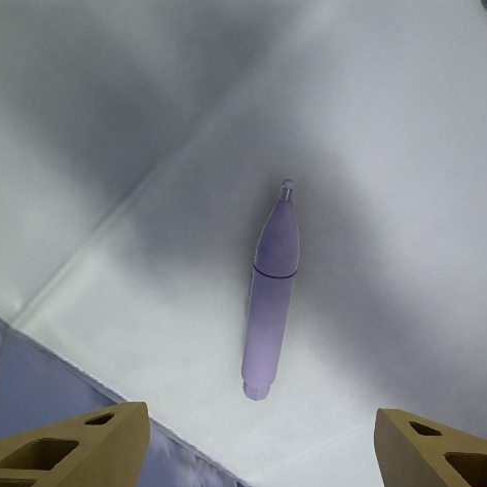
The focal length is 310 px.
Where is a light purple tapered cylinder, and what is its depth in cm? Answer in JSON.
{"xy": [255, 372], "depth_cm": 17.7}
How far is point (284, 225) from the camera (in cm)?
14.2
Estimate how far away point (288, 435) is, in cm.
23.3
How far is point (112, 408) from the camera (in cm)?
8.1
